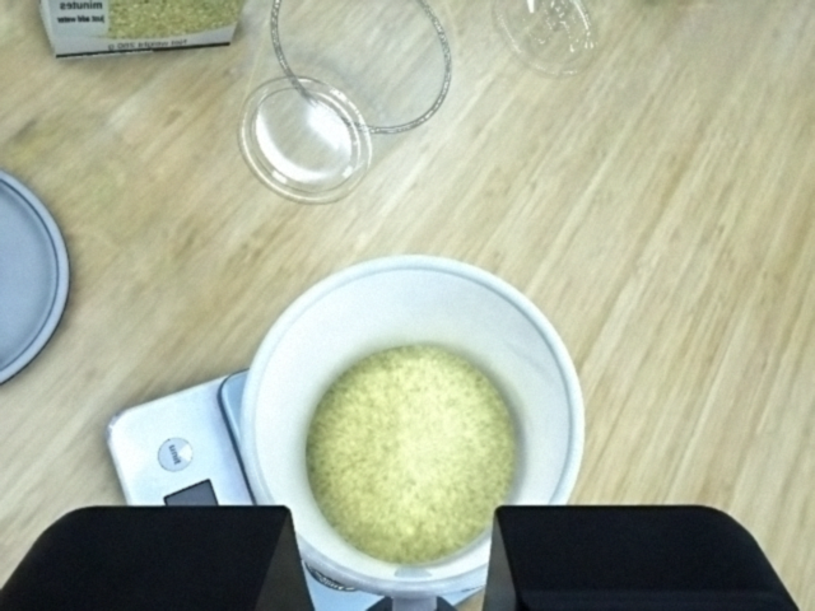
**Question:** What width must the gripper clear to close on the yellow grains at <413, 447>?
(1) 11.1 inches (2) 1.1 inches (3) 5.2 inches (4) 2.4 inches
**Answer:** 4

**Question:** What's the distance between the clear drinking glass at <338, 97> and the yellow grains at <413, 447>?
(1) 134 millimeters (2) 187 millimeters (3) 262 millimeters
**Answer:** 3

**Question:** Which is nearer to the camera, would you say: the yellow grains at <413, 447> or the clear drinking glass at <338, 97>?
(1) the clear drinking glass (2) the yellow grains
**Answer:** 2

